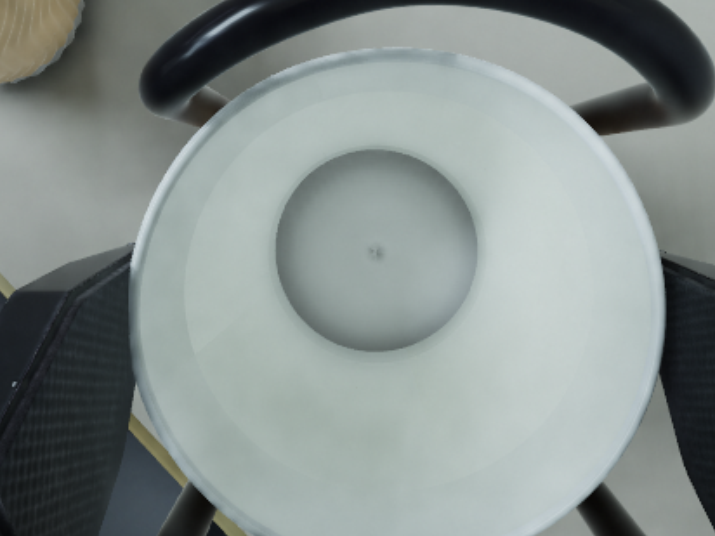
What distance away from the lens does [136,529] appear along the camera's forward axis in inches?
40.86

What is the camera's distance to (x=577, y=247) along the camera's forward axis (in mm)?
113

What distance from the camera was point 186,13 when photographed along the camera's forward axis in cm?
18.8

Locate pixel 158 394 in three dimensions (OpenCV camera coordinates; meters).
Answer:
(-0.028, 0.018, 0.096)

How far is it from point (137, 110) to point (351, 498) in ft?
0.426

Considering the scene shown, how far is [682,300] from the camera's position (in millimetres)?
92

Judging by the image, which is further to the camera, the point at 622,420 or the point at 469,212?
the point at 469,212

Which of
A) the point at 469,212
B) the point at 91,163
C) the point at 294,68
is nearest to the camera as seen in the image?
the point at 294,68

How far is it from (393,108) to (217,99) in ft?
0.103

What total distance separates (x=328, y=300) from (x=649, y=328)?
9.0 cm

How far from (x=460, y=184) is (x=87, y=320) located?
104mm

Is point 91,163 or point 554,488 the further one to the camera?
point 91,163

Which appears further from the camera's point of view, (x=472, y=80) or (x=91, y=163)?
(x=91, y=163)

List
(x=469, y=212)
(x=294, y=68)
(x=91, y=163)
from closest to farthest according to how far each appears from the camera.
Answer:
(x=294, y=68)
(x=469, y=212)
(x=91, y=163)

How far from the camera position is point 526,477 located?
106 mm

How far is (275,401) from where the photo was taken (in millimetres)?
129

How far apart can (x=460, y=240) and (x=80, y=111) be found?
0.113m

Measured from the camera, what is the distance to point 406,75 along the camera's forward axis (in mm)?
96

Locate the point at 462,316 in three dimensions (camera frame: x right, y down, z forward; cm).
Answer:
(2.5, 1.1, 16.8)

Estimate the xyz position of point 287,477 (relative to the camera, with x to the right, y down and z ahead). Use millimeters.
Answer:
(-11, 33, 111)

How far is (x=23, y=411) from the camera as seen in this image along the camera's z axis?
62 mm

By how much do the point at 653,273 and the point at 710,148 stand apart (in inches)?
4.82

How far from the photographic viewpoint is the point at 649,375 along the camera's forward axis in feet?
0.307
